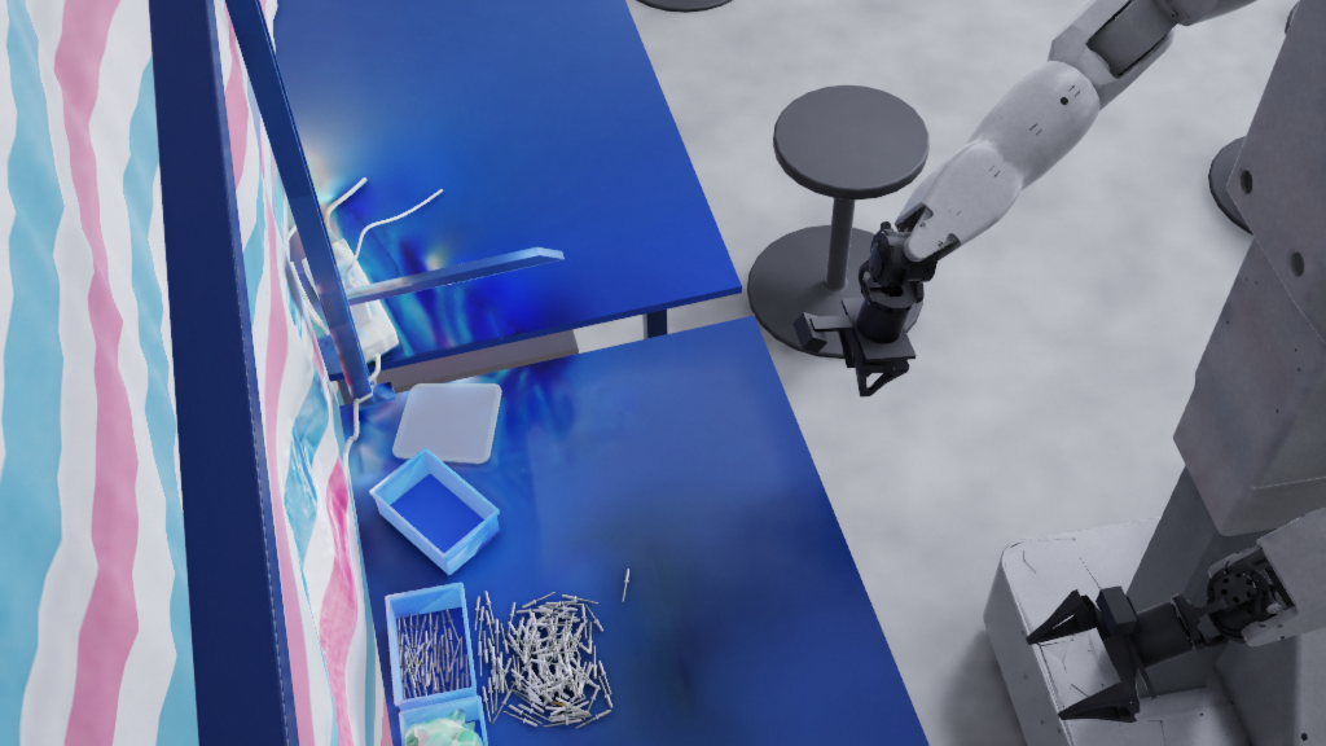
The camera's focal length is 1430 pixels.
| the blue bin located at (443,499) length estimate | 0.15 m |
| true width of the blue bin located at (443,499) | 0.10 m |
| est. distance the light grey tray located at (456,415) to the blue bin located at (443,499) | 0.14 m |
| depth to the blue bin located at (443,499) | 1.88 m |
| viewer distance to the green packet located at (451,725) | 1.62 m |
